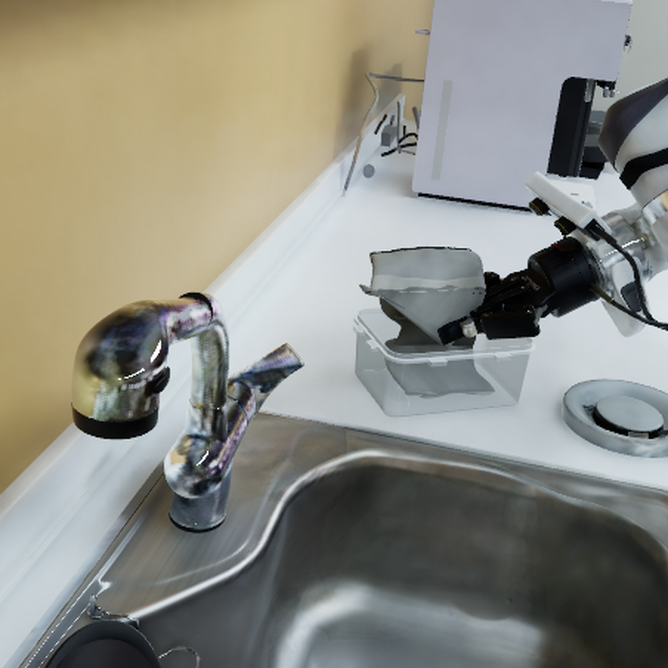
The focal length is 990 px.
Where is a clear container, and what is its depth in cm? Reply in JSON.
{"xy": [399, 383], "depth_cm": 103.5}
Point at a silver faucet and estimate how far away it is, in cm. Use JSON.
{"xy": [209, 488], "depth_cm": 81.3}
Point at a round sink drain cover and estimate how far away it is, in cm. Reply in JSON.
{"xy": [599, 420], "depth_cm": 108.0}
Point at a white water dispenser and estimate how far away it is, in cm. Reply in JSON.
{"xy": [535, 28], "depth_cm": 167.7}
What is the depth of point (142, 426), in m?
0.560
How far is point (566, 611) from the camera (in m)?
1.011
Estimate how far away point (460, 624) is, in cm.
103.4
